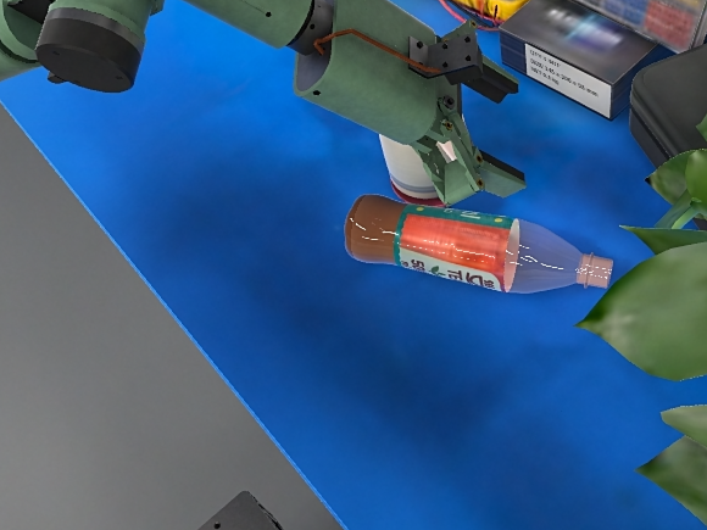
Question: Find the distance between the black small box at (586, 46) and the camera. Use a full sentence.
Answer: In this image, the depth of the black small box at (586, 46) is roughly 31.5 inches.

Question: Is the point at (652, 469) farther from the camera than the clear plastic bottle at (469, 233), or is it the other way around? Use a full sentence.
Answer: Looking at the point at (652, 469) and the clear plastic bottle at (469, 233), the one further back is the clear plastic bottle at (469, 233).

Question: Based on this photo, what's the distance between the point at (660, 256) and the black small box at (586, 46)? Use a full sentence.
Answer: The vector from the point at (660, 256) to the black small box at (586, 46) has a length of 16.1 inches.

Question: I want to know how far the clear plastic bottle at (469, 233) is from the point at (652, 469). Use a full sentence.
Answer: From the clear plastic bottle at (469, 233) to the point at (652, 469) it is 10.0 inches.

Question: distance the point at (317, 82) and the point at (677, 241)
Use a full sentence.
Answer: The distance separating the point at (317, 82) and the point at (677, 241) is roughly 9.3 inches.

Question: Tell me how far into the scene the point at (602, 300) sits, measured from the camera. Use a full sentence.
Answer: The estimated depth of the point at (602, 300) from the camera is 18.7 inches.

